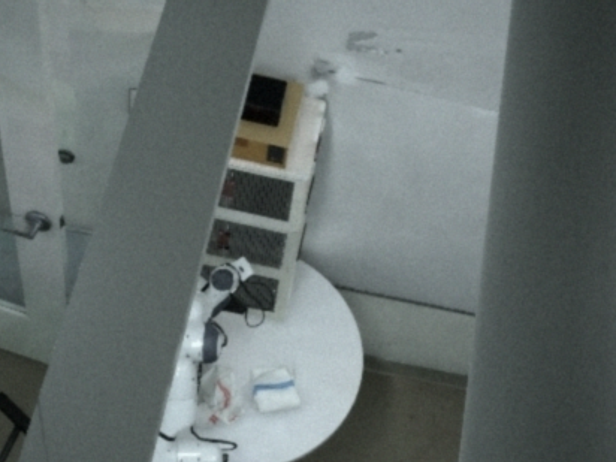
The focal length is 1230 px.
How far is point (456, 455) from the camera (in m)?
4.959
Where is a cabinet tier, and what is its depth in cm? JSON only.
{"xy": [278, 213], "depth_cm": 376.8}
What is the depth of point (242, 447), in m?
4.029
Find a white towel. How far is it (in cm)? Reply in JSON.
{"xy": [213, 401], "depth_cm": 395.3}
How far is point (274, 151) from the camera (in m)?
3.526
